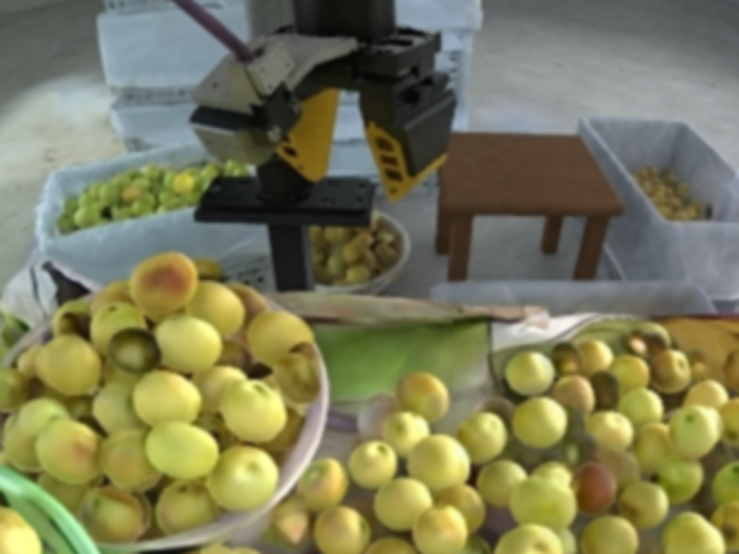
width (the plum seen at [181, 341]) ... 4 cm
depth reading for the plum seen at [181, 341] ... 34 cm
